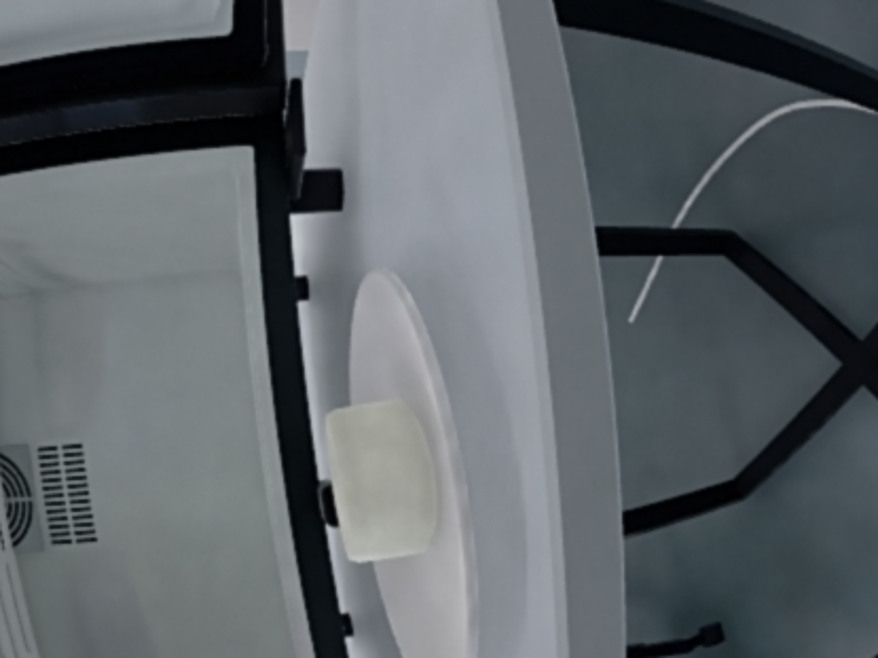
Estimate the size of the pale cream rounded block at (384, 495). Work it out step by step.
True size ~ 5.3 cm
Edges: (370, 404), (395, 556)
Apparent size = sqrt((395 - 370)**2 + (556 - 404)**2) = 154 px
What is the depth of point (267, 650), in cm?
45.6
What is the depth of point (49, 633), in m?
0.399
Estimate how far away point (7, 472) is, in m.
0.403
